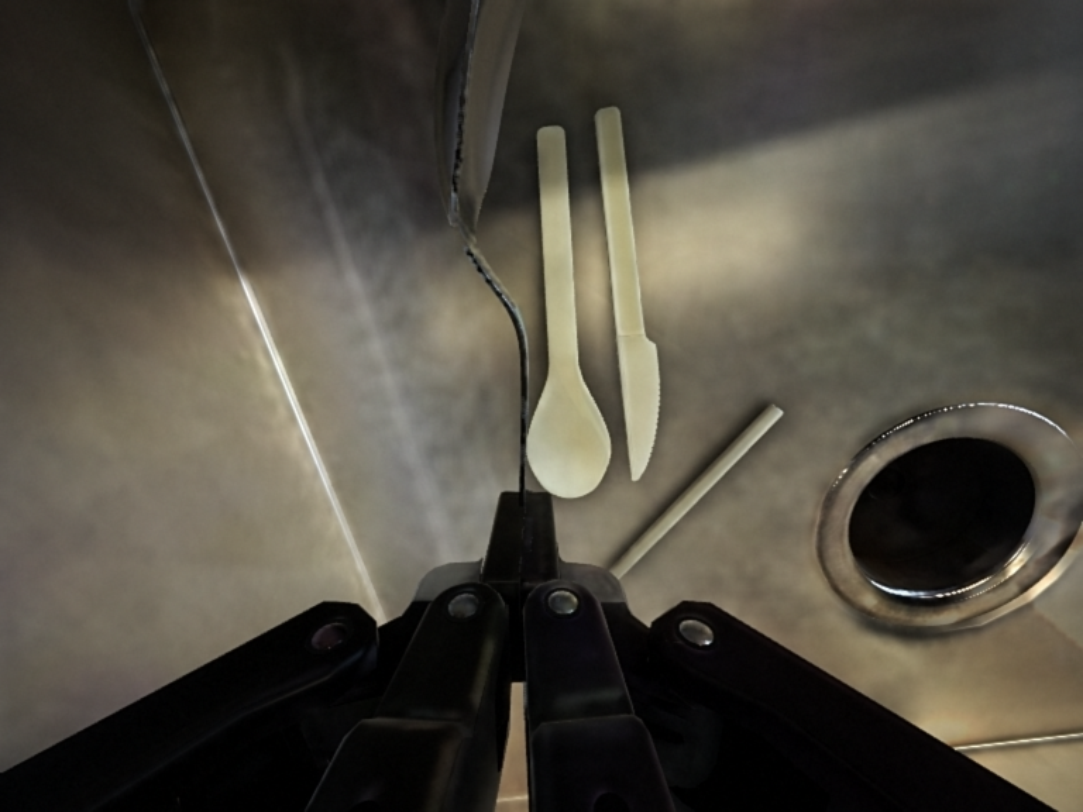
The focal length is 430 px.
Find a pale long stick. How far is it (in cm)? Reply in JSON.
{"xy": [625, 566], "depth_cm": 20.7}
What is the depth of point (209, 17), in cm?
15.3
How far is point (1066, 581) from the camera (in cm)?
20.9
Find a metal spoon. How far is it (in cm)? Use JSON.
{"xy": [463, 30], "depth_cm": 5.2}
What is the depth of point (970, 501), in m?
0.233
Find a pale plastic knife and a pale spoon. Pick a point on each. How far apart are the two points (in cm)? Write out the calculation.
Pale plastic knife: at (638, 360), depth ~ 18.1 cm
Pale spoon: at (554, 448), depth ~ 19.4 cm
Offset in the image plane ~ 5.1 cm
Depth offset = 19.4 - 18.1 = 1.3 cm
Total distance = sqrt(offset in the image plane**2 + depth offset**2) = sqrt(5.1**2 + 1.3**2) = 5.3 cm
